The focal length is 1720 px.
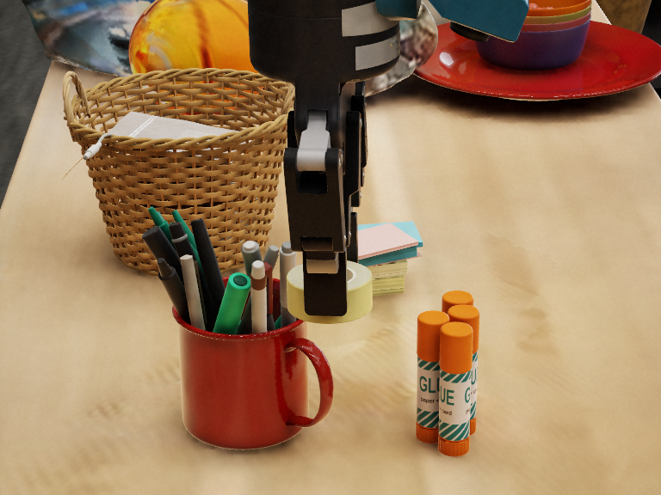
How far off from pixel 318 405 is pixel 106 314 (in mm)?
202

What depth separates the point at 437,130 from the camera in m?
1.56

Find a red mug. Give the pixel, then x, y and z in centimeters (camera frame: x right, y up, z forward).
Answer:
(253, 369), at (-4.6, -7.3, 102.2)

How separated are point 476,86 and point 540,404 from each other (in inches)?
22.47

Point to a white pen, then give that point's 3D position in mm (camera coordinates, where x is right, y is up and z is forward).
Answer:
(194,283), at (-81, -21, 1017)

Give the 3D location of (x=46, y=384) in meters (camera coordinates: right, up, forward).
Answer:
(-0.187, -0.090, 1.127)

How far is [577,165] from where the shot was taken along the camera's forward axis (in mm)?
1481

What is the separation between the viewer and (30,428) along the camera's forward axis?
1.07 metres

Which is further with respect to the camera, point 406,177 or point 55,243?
point 406,177

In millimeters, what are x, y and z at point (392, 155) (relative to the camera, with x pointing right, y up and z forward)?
(55, 80, 1505)

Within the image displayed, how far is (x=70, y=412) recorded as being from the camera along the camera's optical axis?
109.4 centimetres

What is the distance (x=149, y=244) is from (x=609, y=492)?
1.022 feet

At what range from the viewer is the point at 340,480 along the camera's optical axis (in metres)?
1.02

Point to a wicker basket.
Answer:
(261, 218)

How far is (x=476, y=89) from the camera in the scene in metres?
1.58

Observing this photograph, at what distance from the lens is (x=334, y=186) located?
81.4 centimetres

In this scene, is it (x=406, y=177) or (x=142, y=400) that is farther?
(x=406, y=177)

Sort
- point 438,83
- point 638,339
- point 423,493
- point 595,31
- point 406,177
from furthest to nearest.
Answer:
point 595,31 > point 438,83 > point 406,177 > point 638,339 > point 423,493

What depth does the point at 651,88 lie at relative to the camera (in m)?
1.67

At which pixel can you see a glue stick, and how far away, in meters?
(454,446), 1.036 meters

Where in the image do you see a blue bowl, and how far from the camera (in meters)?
(558, 41), 1.666 meters

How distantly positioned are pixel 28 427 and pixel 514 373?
1.044 feet
